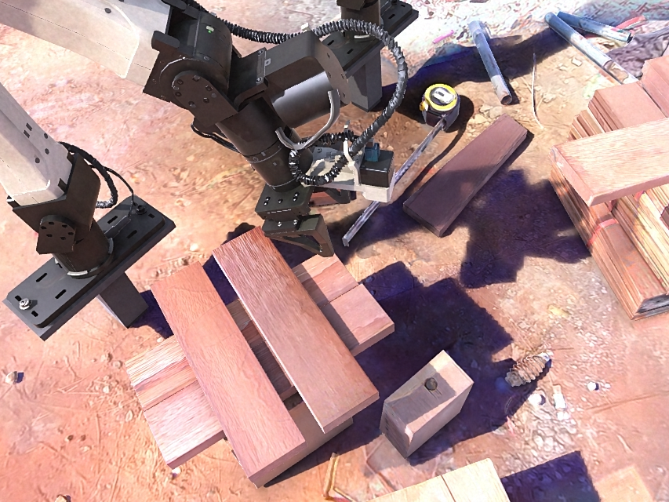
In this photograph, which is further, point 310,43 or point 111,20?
point 310,43

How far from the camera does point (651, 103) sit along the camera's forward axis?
796 millimetres

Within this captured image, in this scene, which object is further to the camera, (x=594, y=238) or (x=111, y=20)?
(x=594, y=238)

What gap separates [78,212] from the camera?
0.65 meters

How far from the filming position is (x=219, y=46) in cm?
52.0

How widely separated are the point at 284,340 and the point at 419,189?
41.5 centimetres

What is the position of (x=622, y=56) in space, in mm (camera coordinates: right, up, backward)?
(532, 359, -1100)

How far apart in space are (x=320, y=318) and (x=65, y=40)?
348mm

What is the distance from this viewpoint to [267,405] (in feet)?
1.95

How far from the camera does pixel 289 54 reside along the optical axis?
52.7 cm

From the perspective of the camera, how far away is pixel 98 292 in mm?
758

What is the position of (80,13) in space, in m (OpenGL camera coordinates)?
(-0.193, 0.181, -0.468)

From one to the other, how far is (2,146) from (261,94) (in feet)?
0.83

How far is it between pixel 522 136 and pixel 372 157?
1.724 feet

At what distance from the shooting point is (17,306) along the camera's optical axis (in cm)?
73.4

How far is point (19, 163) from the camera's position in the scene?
23.61 inches

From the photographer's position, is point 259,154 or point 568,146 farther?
point 259,154

